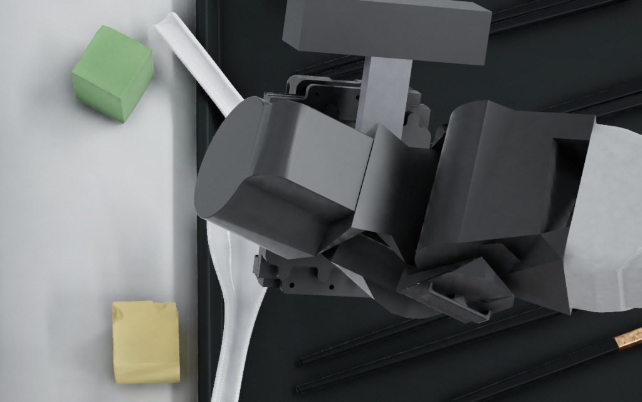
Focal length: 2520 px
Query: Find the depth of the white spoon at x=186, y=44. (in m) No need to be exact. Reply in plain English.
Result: 1.4 metres or so.
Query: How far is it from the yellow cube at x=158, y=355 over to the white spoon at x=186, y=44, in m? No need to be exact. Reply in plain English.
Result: 0.2 metres or so.
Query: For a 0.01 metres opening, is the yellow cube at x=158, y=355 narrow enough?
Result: no
